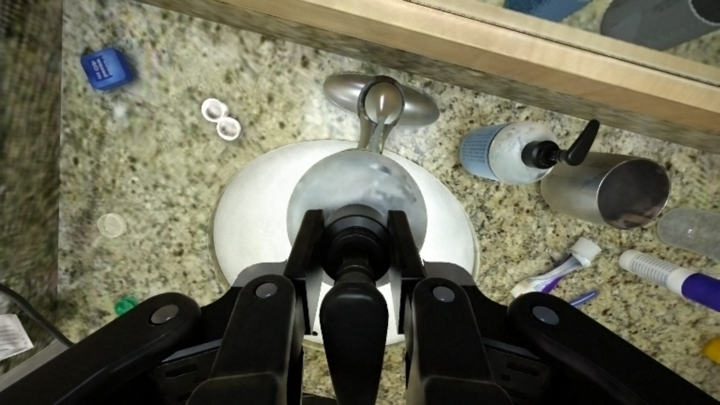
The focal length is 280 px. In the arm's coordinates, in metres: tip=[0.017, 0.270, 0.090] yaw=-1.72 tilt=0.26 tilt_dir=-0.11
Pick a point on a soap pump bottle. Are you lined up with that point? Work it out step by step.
Soap pump bottle: at (508, 142)
Going straight down, the gripper lands at: (356, 229)
Error right in the picture ~ 0.147 m
Error up in the picture ~ 0.035 m
Picture right, in the arm's axes = (cos(yaw), sin(yaw)) = (cos(-1.72), sin(-1.72)) = (-0.149, -0.989)
Picture up, in the arm's axes = (-sin(yaw), cos(yaw)) = (0.989, -0.149)
Move = error right * picture right + error up * picture up = 0.147 * (-0.149, -0.989) + 0.035 * (0.989, -0.149) = (0.013, -0.151) m
Target = tip + move = (0.017, 0.270) + (0.013, -0.151) = (0.030, 0.119) m
Distance to move = sqrt(0.013**2 + (-0.151)**2) = 0.152 m
Lined up (within 0.02 m)? 0.152 >= 0.02, so no
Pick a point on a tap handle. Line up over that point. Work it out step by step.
Tap handle: at (386, 97)
Going straight down, the gripper lands at: (356, 229)
Error right in the picture ~ 0.028 m
Error up in the picture ~ 0.082 m
Picture right, in the arm's axes = (cos(yaw), sin(yaw)) = (cos(-1.72), sin(-1.72)) = (-0.149, -0.989)
Picture up, in the arm's axes = (-sin(yaw), cos(yaw)) = (0.989, -0.149)
Move = error right * picture right + error up * picture up = 0.028 * (-0.149, -0.989) + 0.082 * (0.989, -0.149) = (0.077, -0.040) m
Target = tip + move = (0.017, 0.270) + (0.077, -0.040) = (0.094, 0.230) m
Distance to move = sqrt(0.077**2 + (-0.040)**2) = 0.087 m
Already lined up (within 0.02 m)? 0.087 >= 0.02, so no
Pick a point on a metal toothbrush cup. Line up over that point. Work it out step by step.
Metal toothbrush cup: at (607, 180)
Going straight down, the gripper lands at: (356, 229)
Error right in the picture ~ 0.333 m
Error up in the picture ~ -0.014 m (as if seen from straight overhead; perspective puts the point's pixel above the landing spot)
Picture right, in the arm's axes = (cos(yaw), sin(yaw)) = (cos(-1.72), sin(-1.72)) = (-0.149, -0.989)
Picture up, in the arm's axes = (-sin(yaw), cos(yaw)) = (0.989, -0.149)
Move = error right * picture right + error up * picture up = 0.333 * (-0.149, -0.989) + (-0.014) * (0.989, -0.149) = (-0.063, -0.327) m
Target = tip + move = (0.017, 0.270) + (-0.063, -0.327) = (-0.046, -0.057) m
Distance to move = sqrt((-0.063)**2 + (-0.327)**2) = 0.333 m
Already lined up (within 0.02 m)? 0.333 >= 0.02, so no
